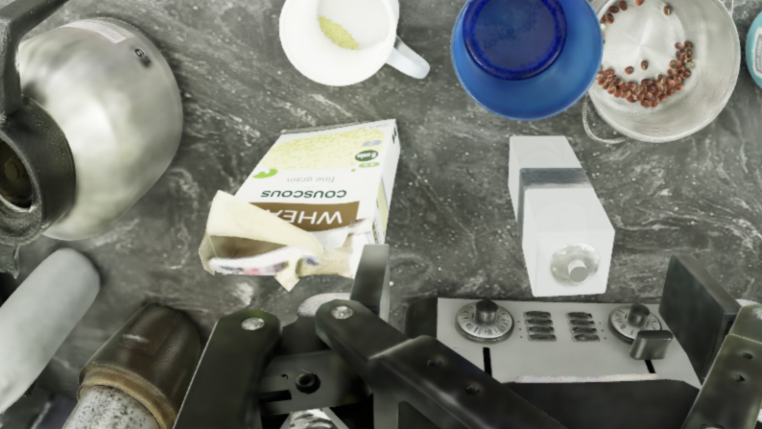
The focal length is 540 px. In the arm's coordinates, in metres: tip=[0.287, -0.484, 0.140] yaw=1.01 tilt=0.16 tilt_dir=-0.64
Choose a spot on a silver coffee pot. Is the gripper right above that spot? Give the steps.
Silver coffee pot: at (119, 98)
Where the gripper would land: (490, 112)
Offset right in the picture ≈ -0.249 m
Offset up in the picture ≈ -0.005 m (measured parallel to the ground, though from here the point appears above the landing spot)
Picture right, in the arm's axes = (cos(yaw), sin(yaw)) = (cos(1.01), sin(1.01)) = (0.532, 0.847)
Picture up, in the arm's axes = (-sin(yaw), cos(yaw)) = (-0.847, 0.532)
Move = offset right * picture right + offset up * picture up = -0.249 * (0.532, 0.847) + (-0.005) * (-0.847, 0.532) = (-0.128, -0.214) m
New position = tip + move = (0.287, -0.484) + (-0.128, -0.214) = (0.159, -0.698) m
Distance to move = sqrt((-0.128)^2 + (-0.214)^2) = 0.249 m
Lined up (within 0.02 m)? 0.249 >= 0.02, so no
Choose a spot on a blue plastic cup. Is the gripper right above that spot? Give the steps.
Blue plastic cup: at (542, 51)
Where the gripper would land: (490, 112)
Offset right in the picture ≈ 0.037 m
Offset up in the picture ≈ 0.026 m
Picture right, in the arm's axes = (cos(yaw), sin(yaw)) = (cos(1.01), sin(1.01)) = (0.532, 0.847)
Picture up, in the arm's axes = (-sin(yaw), cos(yaw)) = (-0.847, 0.532)
Move = offset right * picture right + offset up * picture up = 0.037 * (0.532, 0.847) + 0.026 * (-0.847, 0.532) = (-0.002, 0.045) m
New position = tip + move = (0.287, -0.484) + (-0.002, 0.045) = (0.285, -0.439) m
Distance to move = sqrt((-0.002)^2 + 0.045^2) = 0.045 m
Lined up (within 0.02 m)? 0.045 >= 0.02, so no
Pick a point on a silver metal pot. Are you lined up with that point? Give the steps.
Silver metal pot: at (661, 33)
Where the gripper would land: (490, 112)
Offset right in the picture ≈ 0.143 m
Offset up in the picture ≈ 0.039 m
Picture right, in the arm's axes = (cos(yaw), sin(yaw)) = (cos(1.01), sin(1.01)) = (0.532, 0.847)
Picture up, in the arm's axes = (-sin(yaw), cos(yaw)) = (-0.847, 0.532)
Move = offset right * picture right + offset up * picture up = 0.143 * (0.532, 0.847) + 0.039 * (-0.847, 0.532) = (0.043, 0.142) m
New position = tip + move = (0.287, -0.484) + (0.043, 0.142) = (0.330, -0.342) m
Distance to move = sqrt(0.043^2 + 0.142^2) = 0.148 m
Lined up (within 0.02 m)? 0.148 >= 0.02, so no
